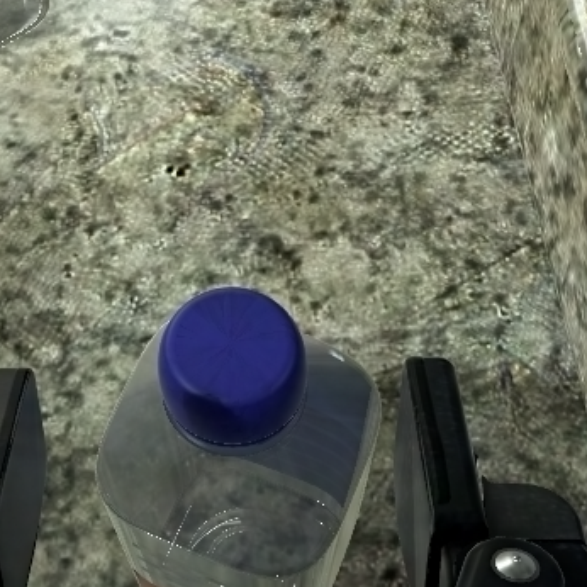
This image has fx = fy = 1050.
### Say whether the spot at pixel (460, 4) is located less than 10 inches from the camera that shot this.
No

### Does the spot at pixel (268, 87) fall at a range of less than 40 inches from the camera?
Yes

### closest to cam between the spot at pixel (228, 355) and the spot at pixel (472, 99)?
The spot at pixel (228, 355)

